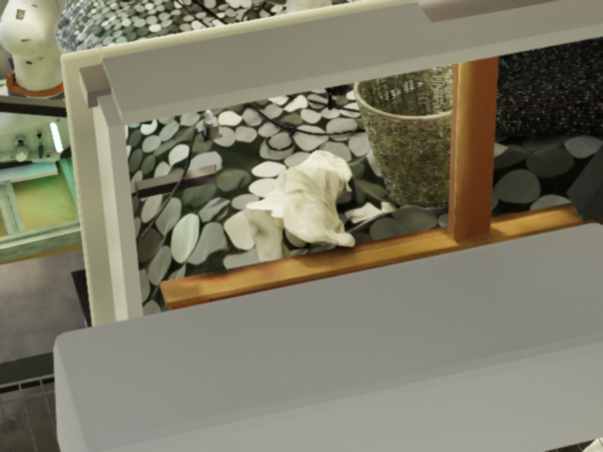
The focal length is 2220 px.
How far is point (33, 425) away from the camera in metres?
5.284

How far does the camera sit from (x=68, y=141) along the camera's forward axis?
4794 millimetres

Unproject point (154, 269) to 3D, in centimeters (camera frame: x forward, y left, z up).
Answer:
(469.7, 30.9, -9.3)

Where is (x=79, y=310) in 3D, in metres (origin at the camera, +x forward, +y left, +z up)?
(5.589, 0.557, -0.212)

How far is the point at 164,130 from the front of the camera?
16.149 feet

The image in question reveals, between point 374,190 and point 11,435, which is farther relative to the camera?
point 11,435

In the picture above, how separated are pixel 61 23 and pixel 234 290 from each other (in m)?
1.388

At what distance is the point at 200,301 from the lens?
4.270 meters

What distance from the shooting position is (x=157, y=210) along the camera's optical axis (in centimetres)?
476.8

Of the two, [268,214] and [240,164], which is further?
[240,164]

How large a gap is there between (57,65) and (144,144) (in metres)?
0.339

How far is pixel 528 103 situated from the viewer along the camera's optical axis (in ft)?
15.597

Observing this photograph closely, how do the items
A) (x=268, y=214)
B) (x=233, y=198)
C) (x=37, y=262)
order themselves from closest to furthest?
(x=268, y=214) → (x=233, y=198) → (x=37, y=262)

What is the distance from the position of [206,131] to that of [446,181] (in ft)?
1.846

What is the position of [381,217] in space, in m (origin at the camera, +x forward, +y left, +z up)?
(4.493, -0.161, 0.016)

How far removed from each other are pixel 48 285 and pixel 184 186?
1.530 m

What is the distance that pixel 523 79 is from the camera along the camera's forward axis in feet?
15.748

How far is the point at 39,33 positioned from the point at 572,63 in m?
1.154

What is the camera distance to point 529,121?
4.759 m

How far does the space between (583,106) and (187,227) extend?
0.885 metres

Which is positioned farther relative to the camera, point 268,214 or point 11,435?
point 11,435

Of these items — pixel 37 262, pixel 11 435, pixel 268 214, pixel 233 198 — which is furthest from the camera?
pixel 37 262

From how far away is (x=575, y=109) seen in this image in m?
4.753
